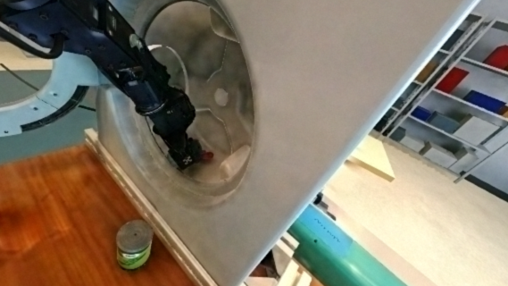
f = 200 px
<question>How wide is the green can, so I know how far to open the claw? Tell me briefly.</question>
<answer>3.9 centimetres or so.</answer>
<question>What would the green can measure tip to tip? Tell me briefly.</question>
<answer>6.9 centimetres or so.</answer>
